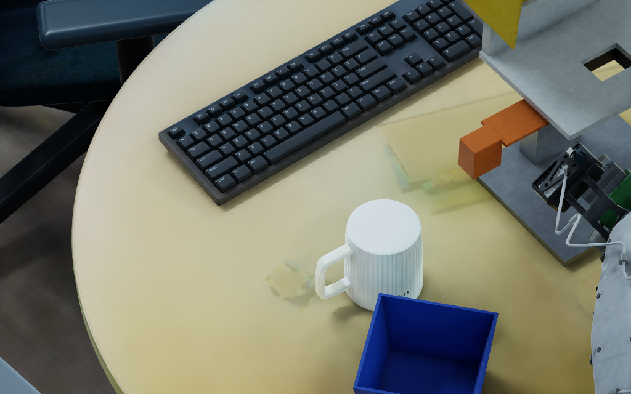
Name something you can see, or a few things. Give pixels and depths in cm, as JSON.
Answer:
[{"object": "white mug", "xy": [389, 231], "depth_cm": 214.3}, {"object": "black keyboard", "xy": [241, 131], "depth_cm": 234.9}]

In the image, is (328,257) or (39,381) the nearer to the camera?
(328,257)

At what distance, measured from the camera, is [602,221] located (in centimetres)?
209.4

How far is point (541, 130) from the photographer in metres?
2.280

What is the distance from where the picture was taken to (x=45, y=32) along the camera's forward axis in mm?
2651

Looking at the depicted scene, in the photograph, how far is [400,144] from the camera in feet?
7.750

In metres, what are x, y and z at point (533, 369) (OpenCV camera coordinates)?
(0.237, 0.188, 2.134)

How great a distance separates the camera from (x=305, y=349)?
2159 millimetres

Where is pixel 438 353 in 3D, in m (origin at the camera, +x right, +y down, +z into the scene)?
(0.134, 0.171, 2.134)

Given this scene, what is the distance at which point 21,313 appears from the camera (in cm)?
315.4

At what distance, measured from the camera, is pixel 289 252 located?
2.252m

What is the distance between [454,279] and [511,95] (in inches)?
11.96

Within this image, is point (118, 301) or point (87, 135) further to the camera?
point (87, 135)

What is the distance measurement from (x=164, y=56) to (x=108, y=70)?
1.317ft

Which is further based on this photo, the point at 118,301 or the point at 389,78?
the point at 389,78

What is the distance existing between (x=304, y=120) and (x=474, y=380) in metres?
0.423

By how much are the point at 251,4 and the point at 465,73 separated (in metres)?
0.301

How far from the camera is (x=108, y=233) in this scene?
2.278 m
